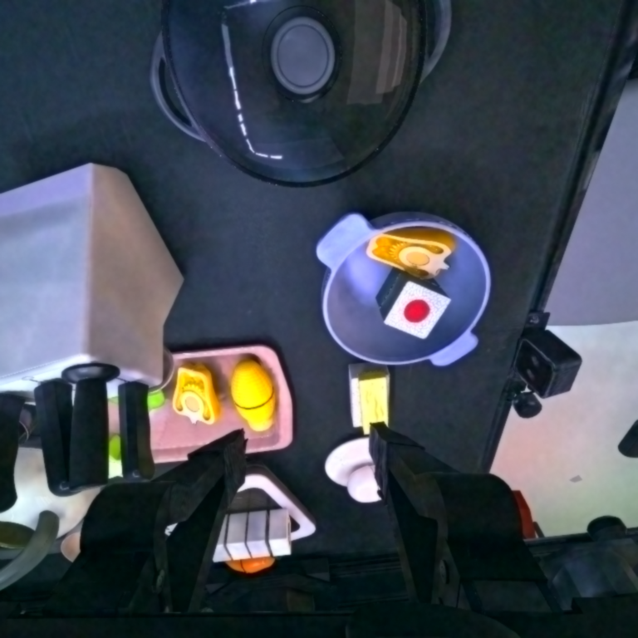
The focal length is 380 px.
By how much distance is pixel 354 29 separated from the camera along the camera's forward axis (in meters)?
0.17

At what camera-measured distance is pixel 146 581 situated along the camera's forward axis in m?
0.09

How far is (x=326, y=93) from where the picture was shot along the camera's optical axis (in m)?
0.18

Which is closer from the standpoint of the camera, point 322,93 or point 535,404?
point 322,93

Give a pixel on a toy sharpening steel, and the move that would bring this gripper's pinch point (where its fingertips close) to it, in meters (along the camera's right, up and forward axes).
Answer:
[87,390], offset (-0.106, 0.023, 0.007)

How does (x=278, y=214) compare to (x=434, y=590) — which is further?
(x=278, y=214)

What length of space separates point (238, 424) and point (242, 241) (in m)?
0.21

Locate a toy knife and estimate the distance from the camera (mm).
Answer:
(142, 468), 203 mm

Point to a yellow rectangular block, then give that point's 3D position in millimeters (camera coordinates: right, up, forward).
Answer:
[368, 389], at (46, -65, 351)

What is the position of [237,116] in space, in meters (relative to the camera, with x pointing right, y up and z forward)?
(-0.039, 0.097, 0.183)

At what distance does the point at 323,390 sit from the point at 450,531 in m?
0.30

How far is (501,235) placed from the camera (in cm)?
30.6

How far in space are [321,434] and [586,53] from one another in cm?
39.3

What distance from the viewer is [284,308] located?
0.33 m

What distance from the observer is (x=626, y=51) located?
24.0cm

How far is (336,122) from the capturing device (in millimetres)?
186

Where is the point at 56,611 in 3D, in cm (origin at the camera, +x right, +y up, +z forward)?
(-5.5, -6.2, 8.0)

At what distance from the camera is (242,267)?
30.7cm

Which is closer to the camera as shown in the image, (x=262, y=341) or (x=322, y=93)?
(x=322, y=93)

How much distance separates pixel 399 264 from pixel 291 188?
0.10 meters
